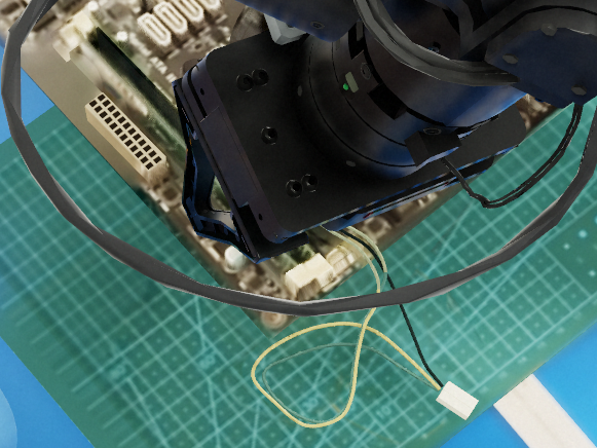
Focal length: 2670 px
how far away is the surface at 158,255 from the camera in this shot
Answer:
108.2 cm from the camera.
I'd like the distance from the camera to the surface at 121,303.
Answer:
The depth is 107.4 cm.
As seen in the photo, which lies farther from the camera: the surface at 293,157 or the surface at 227,378?
Answer:
The surface at 227,378 lies farther out.
distance camera the surface at 164,80
Answer:
Approximately 110.7 cm.
How far is the surface at 398,376 from me, looking through this camera?
Answer:
Maybe 105.8 cm.
